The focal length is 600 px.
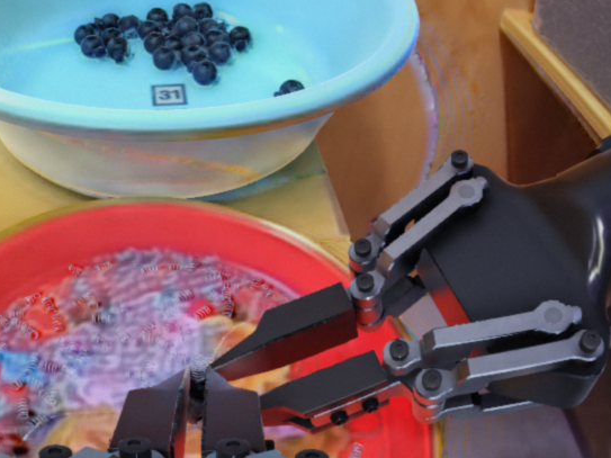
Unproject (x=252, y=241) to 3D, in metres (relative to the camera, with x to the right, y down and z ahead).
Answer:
(-0.025, 0.006, 0.286)

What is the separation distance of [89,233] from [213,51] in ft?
0.628

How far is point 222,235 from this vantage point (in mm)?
288

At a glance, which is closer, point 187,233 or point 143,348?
point 143,348

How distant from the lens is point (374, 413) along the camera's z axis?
25.1 cm

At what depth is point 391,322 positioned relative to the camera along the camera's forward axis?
0.835 feet

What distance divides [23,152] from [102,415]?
149mm

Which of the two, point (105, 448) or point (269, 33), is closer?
point (105, 448)

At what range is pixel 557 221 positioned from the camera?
0.183m

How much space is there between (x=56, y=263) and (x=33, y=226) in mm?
24

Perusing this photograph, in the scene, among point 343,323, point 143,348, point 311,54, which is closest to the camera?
point 343,323

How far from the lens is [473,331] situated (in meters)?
0.163

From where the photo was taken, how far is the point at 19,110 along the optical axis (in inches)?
8.56

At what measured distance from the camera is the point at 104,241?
0.282 metres

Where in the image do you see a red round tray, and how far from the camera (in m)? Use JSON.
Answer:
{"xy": [147, 230], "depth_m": 0.286}

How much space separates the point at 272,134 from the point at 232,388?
16.9 centimetres

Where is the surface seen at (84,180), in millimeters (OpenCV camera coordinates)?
(-114, -24, 295)

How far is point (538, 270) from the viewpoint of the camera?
17.8 centimetres
